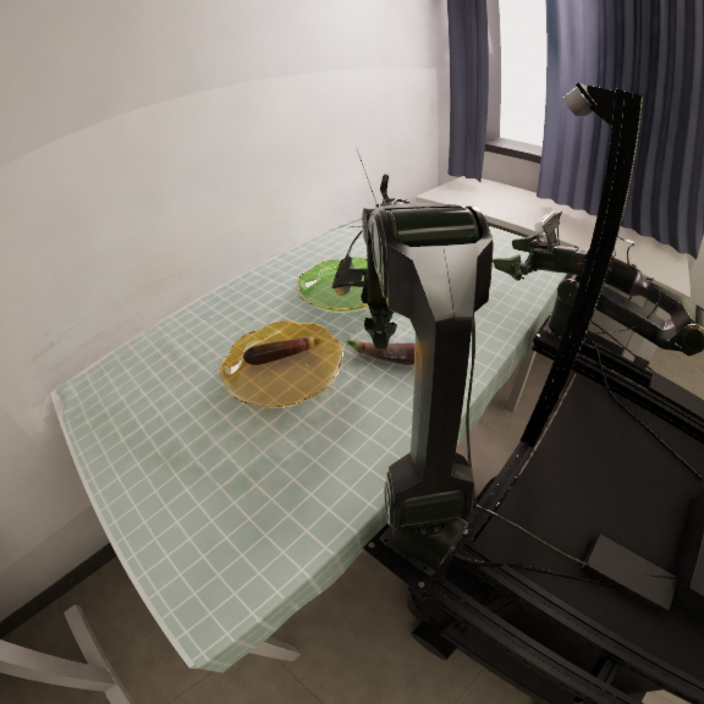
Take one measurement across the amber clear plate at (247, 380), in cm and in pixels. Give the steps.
Actual size ≈ 24.5 cm
Edge pixels: (226, 388), (338, 341)
Size in pixels = √((338 − 226)² + (388 − 341)²) = 121 px
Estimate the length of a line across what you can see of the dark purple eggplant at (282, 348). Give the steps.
Actual size ≈ 16.8 cm
Edge pixels: (243, 359), (322, 339)
Size in pixels = √((322 − 243)² + (359 − 339)²) = 81 px
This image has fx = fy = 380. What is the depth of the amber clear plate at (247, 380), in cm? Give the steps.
Distance from the camera = focal length × actual size ÷ size in pixels = 380 × 24.5 ÷ 121 = 76.9 cm
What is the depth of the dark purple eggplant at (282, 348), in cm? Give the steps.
Distance from the camera = focal length × actual size ÷ size in pixels = 380 × 16.8 ÷ 81 = 78.8 cm
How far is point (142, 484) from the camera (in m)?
0.596
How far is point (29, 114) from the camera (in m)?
0.512
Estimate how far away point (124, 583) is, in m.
1.094
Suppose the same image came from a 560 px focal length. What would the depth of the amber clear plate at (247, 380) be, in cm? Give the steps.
Distance from the camera = focal length × actual size ÷ size in pixels = 560 × 24.5 ÷ 121 = 113.4 cm
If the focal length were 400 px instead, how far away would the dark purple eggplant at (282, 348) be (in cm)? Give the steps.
Distance from the camera = focal length × actual size ÷ size in pixels = 400 × 16.8 ÷ 81 = 83.0 cm
